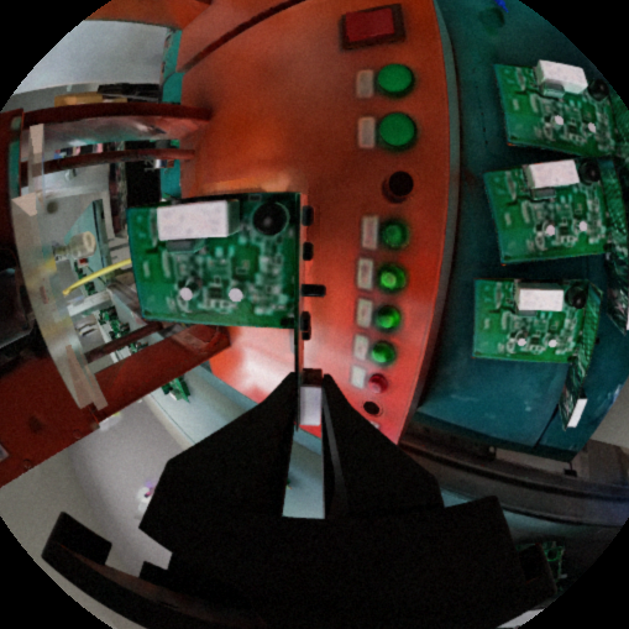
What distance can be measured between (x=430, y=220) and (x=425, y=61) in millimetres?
72

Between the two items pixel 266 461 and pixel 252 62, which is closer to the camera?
pixel 266 461

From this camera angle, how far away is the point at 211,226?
8.1 centimetres

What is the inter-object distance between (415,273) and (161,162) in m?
0.36

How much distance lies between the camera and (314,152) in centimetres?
10.7

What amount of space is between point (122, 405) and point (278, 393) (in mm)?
132

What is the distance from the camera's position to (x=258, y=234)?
96mm

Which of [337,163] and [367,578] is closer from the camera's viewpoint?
[367,578]

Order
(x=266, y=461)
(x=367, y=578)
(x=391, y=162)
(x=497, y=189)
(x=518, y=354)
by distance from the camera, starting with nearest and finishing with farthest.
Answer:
(x=367, y=578) → (x=266, y=461) → (x=391, y=162) → (x=497, y=189) → (x=518, y=354)

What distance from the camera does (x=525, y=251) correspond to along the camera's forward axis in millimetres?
114

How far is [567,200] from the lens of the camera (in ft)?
0.28

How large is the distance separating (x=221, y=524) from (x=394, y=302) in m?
0.11

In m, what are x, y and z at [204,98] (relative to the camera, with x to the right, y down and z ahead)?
(-0.081, -0.158, 0.130)

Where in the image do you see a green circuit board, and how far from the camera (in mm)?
(221, 271), 103 mm

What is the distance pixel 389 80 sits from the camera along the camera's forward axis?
7.0cm

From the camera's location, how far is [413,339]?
11.5cm

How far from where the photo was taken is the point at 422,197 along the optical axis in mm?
89

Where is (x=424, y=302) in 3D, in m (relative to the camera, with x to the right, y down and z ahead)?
(0.048, -0.005, 0.106)
